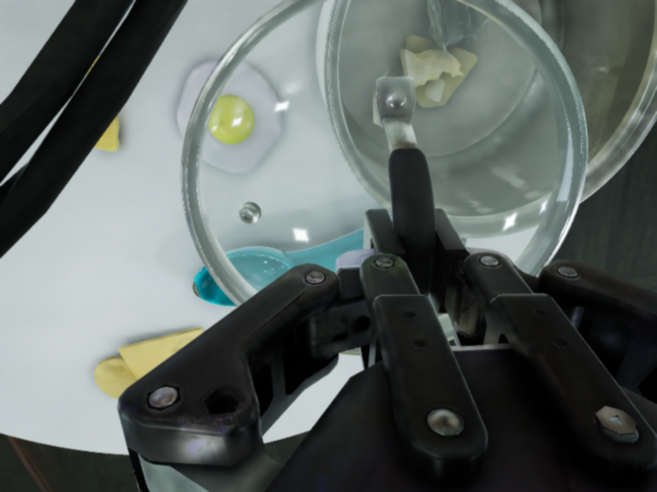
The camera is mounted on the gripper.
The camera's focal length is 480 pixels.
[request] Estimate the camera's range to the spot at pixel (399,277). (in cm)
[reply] 11.6
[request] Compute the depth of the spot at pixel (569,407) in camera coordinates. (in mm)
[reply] 74
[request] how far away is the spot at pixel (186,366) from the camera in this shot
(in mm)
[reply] 87
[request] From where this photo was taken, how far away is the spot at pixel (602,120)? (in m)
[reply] 0.269
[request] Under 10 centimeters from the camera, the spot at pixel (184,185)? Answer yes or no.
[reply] No
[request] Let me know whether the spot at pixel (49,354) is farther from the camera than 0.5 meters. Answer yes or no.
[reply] No
